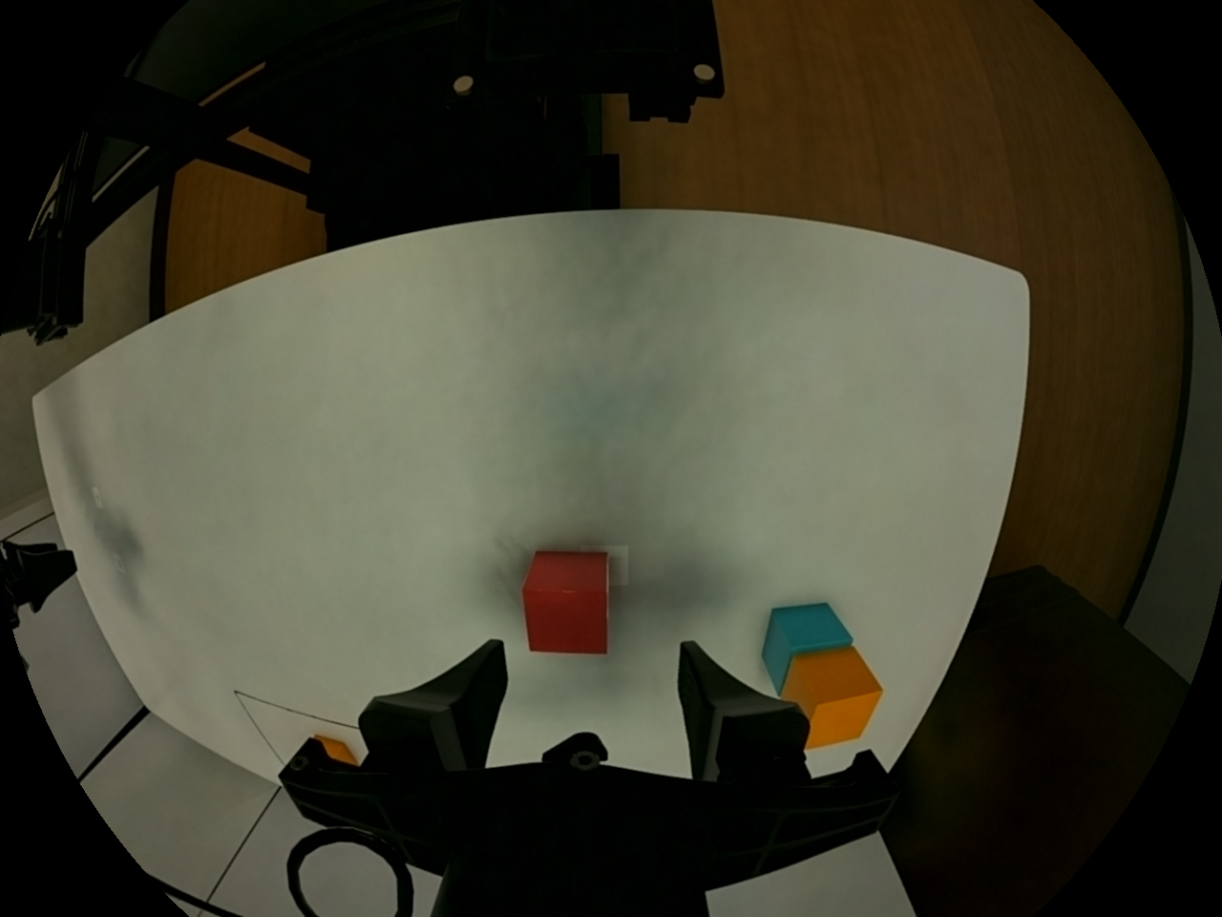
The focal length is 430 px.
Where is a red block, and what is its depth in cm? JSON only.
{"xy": [567, 626], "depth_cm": 19.8}
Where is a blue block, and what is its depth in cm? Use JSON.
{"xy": [820, 621], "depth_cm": 22.3}
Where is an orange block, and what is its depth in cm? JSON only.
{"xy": [837, 684], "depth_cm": 17.7}
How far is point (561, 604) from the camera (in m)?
0.195
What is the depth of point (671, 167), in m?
0.809
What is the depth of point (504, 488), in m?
0.222
